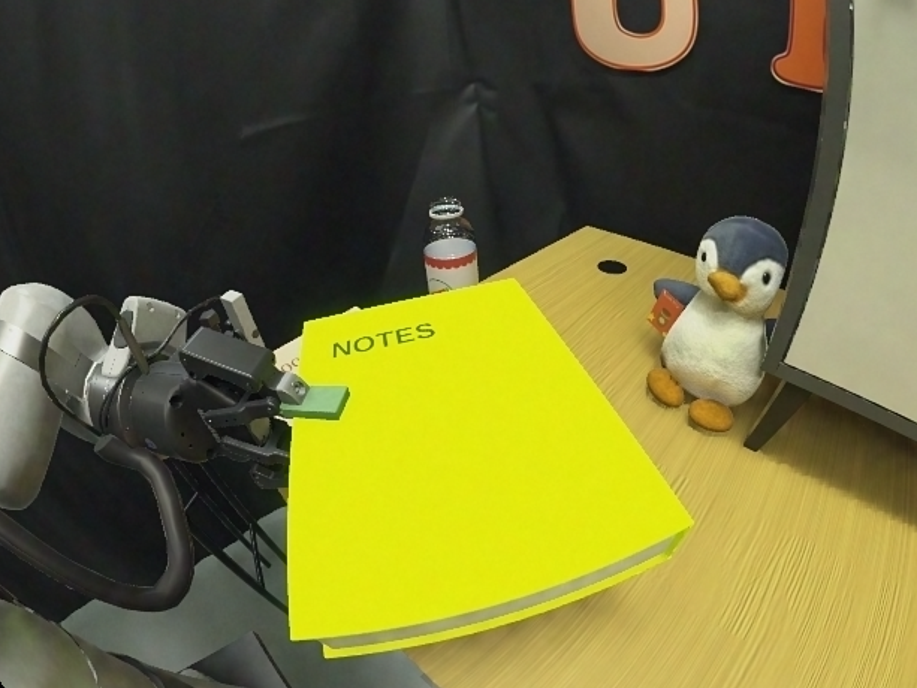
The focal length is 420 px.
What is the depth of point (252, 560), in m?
0.957
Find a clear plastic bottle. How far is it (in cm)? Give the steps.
Position in the image: (443, 232)
Edges: (423, 247), (475, 241)
Size in pixels = √((475 - 423)² + (247 - 241)²) = 52 px
Actual size ≈ 6.2 cm
Distance = focal length · actual size / size in pixels = 420 · 6.2 / 52 = 50.1 cm
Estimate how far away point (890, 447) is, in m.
0.307
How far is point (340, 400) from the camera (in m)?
0.226
